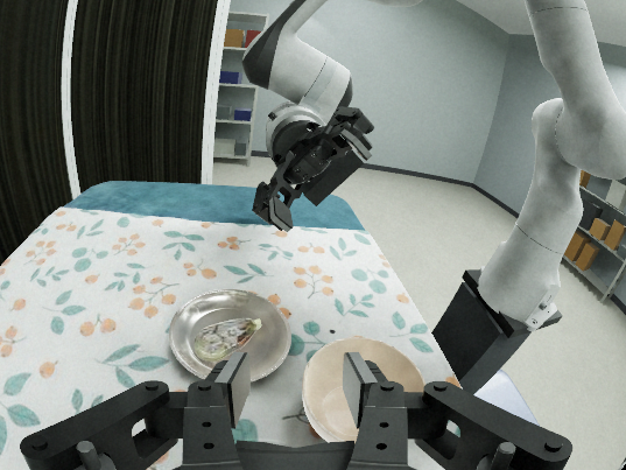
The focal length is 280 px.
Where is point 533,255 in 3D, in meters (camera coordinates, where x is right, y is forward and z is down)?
(0.360, 0.357, 0.037)

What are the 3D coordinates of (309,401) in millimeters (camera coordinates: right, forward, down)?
(-1, 235, 160)

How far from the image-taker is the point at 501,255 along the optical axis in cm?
42.5

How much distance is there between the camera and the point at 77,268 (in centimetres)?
32.4

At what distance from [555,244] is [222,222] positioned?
606mm

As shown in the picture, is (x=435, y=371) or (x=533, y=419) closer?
(x=435, y=371)

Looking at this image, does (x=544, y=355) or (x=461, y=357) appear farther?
(x=544, y=355)

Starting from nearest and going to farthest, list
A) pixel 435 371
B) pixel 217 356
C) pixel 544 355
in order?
pixel 217 356 < pixel 435 371 < pixel 544 355

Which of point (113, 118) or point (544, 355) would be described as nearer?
point (113, 118)

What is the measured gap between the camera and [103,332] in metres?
0.254

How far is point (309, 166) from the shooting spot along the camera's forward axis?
0.278m

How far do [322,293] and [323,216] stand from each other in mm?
263

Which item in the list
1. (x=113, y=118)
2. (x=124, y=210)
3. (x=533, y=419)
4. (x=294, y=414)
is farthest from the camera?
(x=113, y=118)

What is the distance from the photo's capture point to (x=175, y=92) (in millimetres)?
925

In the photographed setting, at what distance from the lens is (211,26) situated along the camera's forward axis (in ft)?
2.841

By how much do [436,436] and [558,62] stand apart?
46.9cm

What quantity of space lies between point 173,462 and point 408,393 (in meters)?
0.222

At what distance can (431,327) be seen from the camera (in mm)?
1393

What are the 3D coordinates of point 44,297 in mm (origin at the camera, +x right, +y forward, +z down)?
(-376, 256, 94)

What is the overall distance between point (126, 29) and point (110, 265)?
915 millimetres

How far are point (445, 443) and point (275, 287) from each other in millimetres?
345

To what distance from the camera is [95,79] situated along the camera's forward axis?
0.669 metres

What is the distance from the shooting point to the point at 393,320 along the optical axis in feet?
1.253
